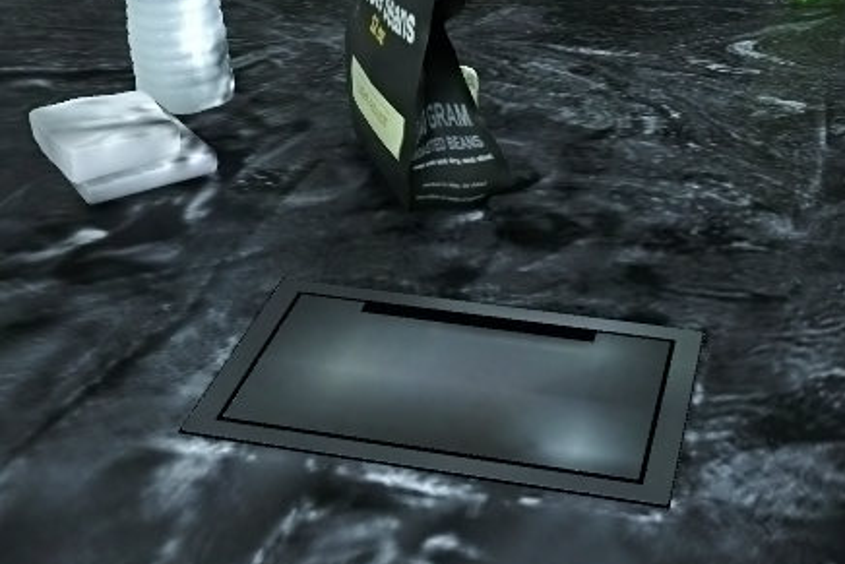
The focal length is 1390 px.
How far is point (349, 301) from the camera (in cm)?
71.8
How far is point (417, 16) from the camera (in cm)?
73.1
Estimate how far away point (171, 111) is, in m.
0.90
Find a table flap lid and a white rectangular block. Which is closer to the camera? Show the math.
Table flap lid: at (535, 406), depth ~ 64.3 cm
White rectangular block: at (119, 154), depth ~ 80.9 cm
Comparison: 64.3 < 80.9
Closer: table flap lid
